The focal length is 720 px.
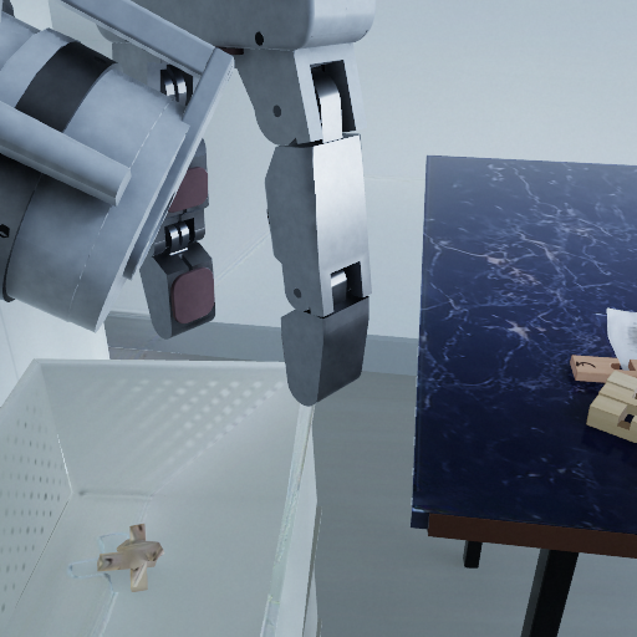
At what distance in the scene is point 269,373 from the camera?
0.837 m

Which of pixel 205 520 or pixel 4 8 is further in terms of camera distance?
pixel 205 520

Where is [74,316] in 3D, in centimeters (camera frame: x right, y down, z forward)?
(-7.8, -0.1, 23.0)

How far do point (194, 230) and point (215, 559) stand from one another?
544mm

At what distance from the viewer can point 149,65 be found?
349 millimetres

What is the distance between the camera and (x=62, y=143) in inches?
7.32

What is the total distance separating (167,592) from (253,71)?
663mm

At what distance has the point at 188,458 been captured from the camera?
2.960 ft

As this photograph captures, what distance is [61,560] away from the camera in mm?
840

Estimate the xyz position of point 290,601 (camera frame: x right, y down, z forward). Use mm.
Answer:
(-26, 261, 663)

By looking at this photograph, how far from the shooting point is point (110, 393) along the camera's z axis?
2.825 ft

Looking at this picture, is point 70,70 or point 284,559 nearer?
point 70,70

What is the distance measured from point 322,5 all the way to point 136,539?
701 millimetres

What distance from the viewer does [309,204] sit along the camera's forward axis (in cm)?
30.3

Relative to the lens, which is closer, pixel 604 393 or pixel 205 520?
pixel 604 393

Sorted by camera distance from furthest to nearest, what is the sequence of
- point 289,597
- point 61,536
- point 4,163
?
point 61,536
point 289,597
point 4,163

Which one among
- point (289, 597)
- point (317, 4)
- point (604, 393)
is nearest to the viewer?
point (317, 4)

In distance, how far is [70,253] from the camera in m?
0.210

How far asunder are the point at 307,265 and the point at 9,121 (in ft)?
0.510

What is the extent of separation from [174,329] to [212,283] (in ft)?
0.115

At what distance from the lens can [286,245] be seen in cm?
32.2

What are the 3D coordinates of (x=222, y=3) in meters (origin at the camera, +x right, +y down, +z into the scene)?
(-0.040, -0.130, 0.296)

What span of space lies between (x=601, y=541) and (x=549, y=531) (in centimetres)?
3.5
